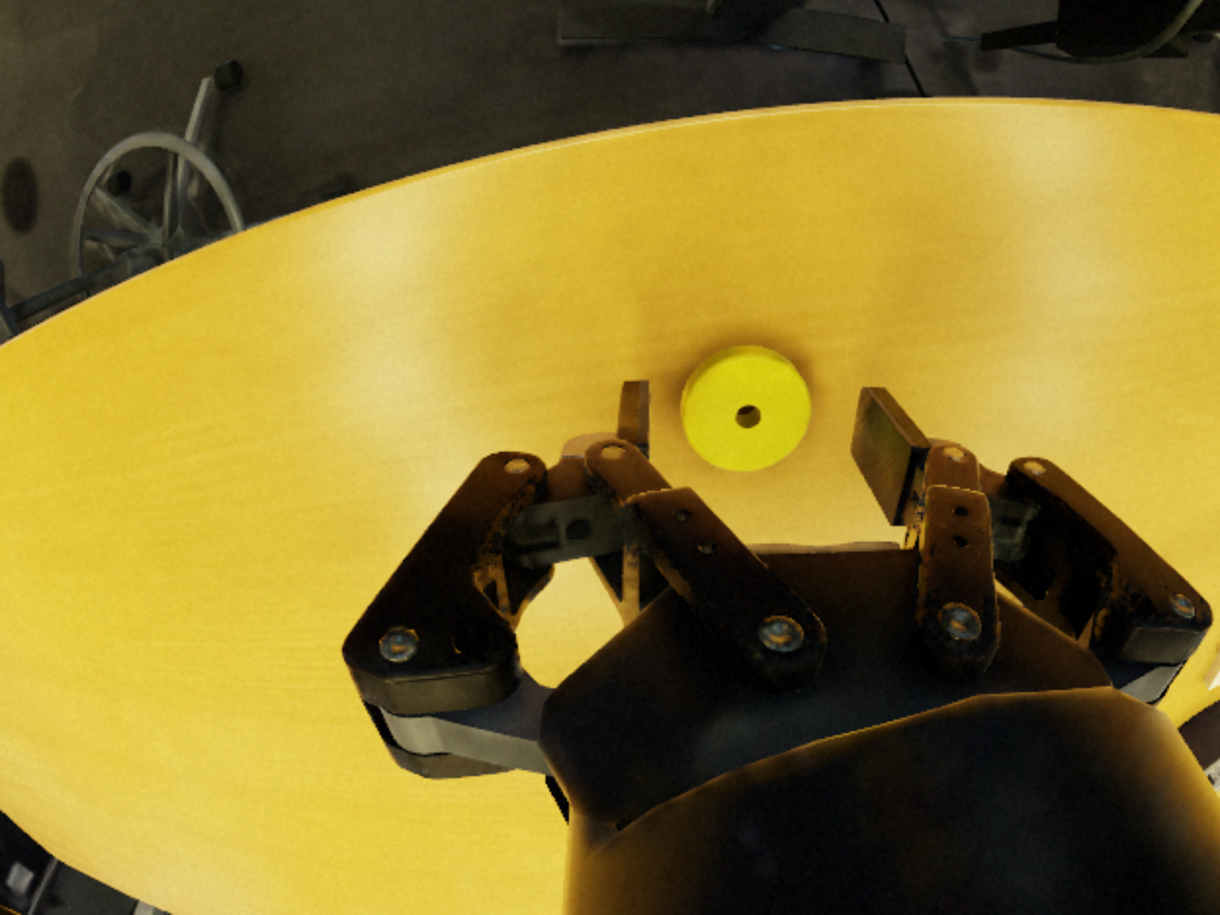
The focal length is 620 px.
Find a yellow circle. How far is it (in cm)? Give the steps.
Location: (738, 372)
Endpoints: (680, 408), (811, 408)
Apparent span = 811 - 680 = 131 px
Real span ~ 3.8 cm
Depth = focal length * real span / apparent span = 620 * 3.8 / 131 = 18.0 cm
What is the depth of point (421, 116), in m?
1.025
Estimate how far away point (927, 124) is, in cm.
14.8
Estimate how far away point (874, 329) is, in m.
0.175
